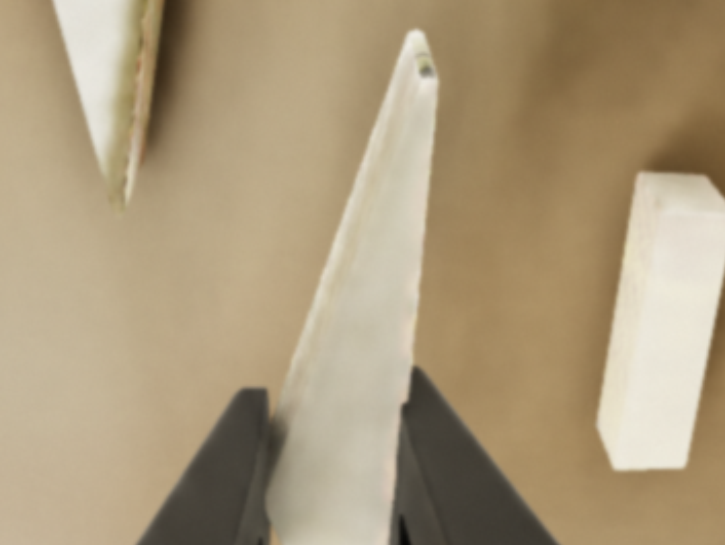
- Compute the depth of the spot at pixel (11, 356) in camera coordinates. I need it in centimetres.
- 11.9 cm
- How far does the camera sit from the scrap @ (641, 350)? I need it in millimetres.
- 107 mm
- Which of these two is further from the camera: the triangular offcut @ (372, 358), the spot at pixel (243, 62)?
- the spot at pixel (243, 62)
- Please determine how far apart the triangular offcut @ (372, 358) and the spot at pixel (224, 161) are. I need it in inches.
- 1.6 in
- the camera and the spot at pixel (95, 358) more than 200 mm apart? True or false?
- false
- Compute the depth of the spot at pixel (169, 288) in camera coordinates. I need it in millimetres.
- 112 mm
